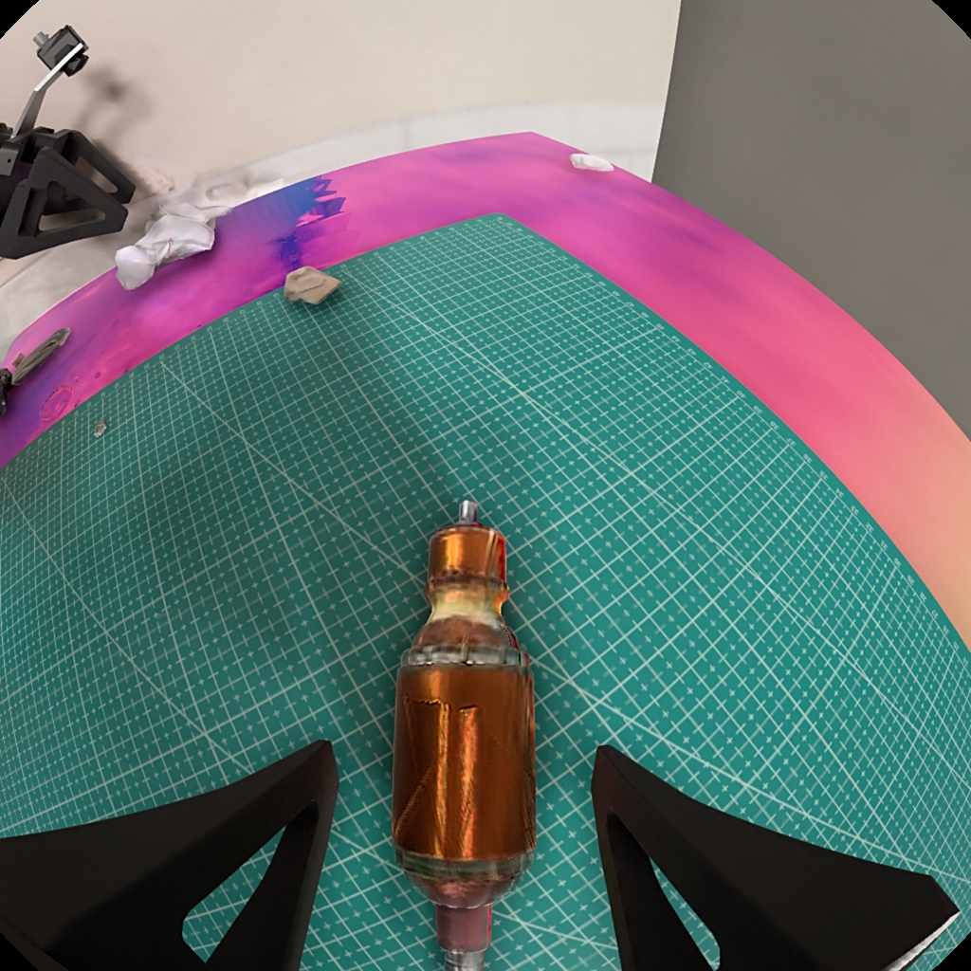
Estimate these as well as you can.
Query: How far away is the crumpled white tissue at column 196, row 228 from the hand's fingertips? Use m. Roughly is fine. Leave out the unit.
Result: 0.37
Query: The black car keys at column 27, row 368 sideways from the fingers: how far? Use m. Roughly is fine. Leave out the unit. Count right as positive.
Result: -0.33
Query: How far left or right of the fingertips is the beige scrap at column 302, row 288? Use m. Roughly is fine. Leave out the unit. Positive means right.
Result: -0.08
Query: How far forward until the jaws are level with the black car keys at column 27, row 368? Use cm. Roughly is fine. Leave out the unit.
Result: 14
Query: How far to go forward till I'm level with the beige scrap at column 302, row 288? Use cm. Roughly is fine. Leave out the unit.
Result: 13
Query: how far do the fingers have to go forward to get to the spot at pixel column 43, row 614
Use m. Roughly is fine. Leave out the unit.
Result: 0.03
